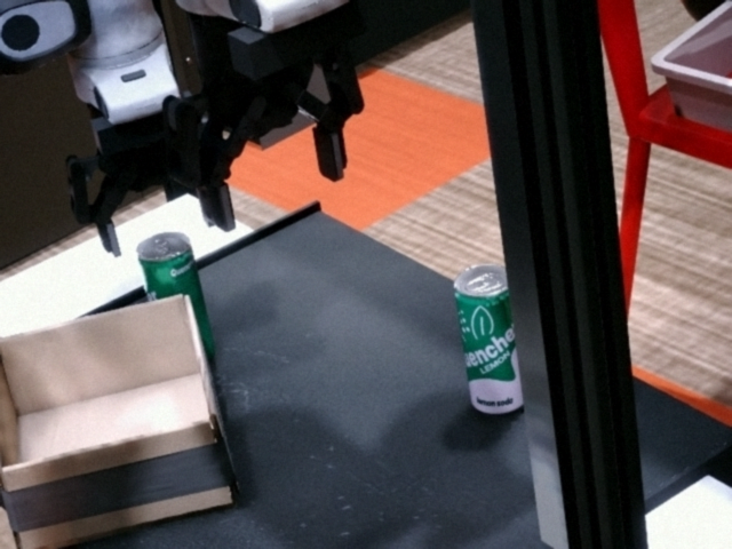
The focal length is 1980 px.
> Camera distance of pixel <337, 408>? Report lengths in m. Roughly is fine. Tell me briefly.
Around 1.8 m.
> Say the depth of the box at <79, 412>. Report lengths in m. Roughly is fine. Tell me briefly.
Its depth is about 1.9 m.
> Tell me how far into the scene pixel <309, 360> sits, measured from the camera. Report lengths in m. Roughly is fine. Tell me briefly.
Depth: 1.9 m.
> Let me know the depth of pixel <72, 453>. Report lengths in m. Roughly is fine. Tell me briefly.
Its depth is about 1.6 m.
> For this image, is pixel <490, 375> less than 1 m away from the camera?
no
> What's the depth to pixel <61, 437>? Report lengths in m. Roughly is fine. Tell me briefly.
Depth: 1.8 m.
> Give me the direct distance from the box at <79, 412> to pixel <72, 453>. Report lengths in m. Roughly is fine. Tell me briefly.
0.2 m
> how far pixel <151, 443> from pixel <490, 375>
Report lengths in m. Roughly is fine. Tell me briefly.
Looks like 0.3 m.
